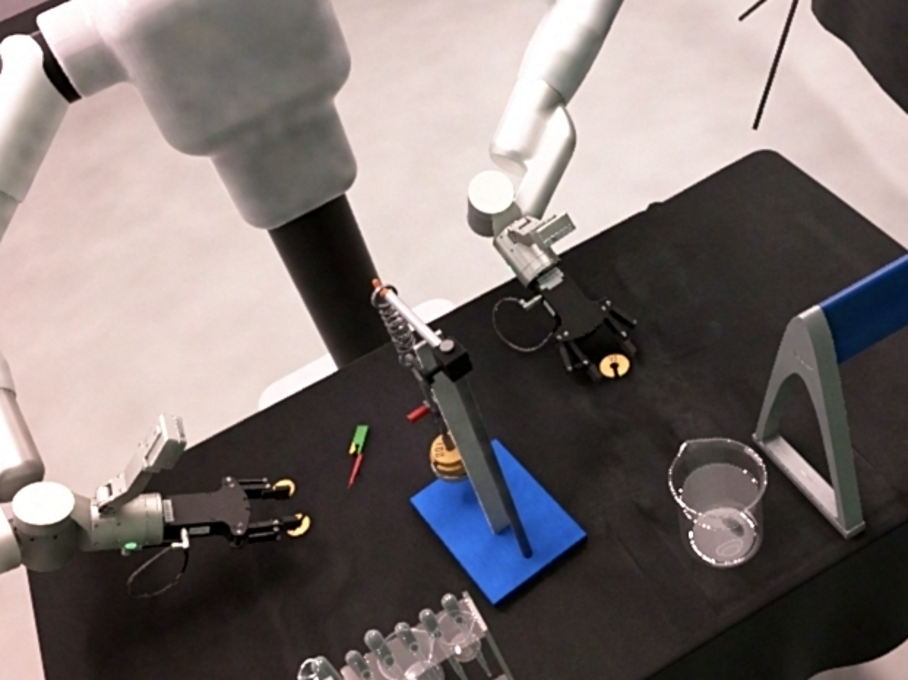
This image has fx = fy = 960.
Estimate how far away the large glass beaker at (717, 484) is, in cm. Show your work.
Actual size ≈ 13.5 cm
Endpoints: (717, 439), (717, 567)
Apparent size = 567 − 439 = 128 px
Distance from the camera = focal length × actual size / apparent size = 960 × 13.5 / 128 = 101.2 cm
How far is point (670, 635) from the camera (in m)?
0.97
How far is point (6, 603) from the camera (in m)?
2.15
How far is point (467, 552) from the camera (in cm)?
107.1
